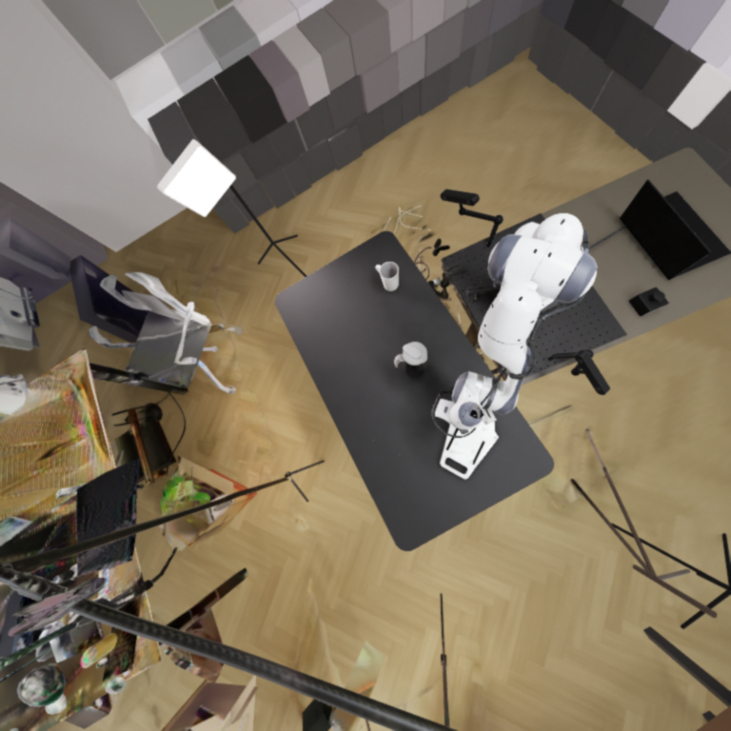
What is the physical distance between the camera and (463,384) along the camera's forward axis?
885 millimetres

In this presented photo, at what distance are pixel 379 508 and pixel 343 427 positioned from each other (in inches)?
13.91

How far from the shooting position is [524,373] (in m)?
0.76

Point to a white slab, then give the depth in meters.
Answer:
(459, 452), 1.143 meters

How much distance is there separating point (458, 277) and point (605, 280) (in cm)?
60.7

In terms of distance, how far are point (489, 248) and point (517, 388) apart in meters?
0.81

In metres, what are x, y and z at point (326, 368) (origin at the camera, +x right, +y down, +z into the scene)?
(-0.177, 0.015, 1.336)

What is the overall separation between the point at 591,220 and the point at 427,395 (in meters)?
1.08

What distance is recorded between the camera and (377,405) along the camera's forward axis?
1.26 metres

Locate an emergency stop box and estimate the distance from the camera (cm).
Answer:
[642,307], 115.2 cm

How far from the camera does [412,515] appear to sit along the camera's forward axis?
44.84 inches

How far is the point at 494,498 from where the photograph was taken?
3.628 ft

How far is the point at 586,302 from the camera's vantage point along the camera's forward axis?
1.22 m

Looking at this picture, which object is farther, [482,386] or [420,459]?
[420,459]

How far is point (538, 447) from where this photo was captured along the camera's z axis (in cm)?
112.0

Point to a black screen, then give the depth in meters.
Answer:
(671, 253), 1.120 meters

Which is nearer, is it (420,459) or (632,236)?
(420,459)

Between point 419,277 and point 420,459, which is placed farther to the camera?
point 419,277

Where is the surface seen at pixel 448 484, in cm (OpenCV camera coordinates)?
(32.8, 46.6, 114.3)

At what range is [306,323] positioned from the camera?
4.617 ft
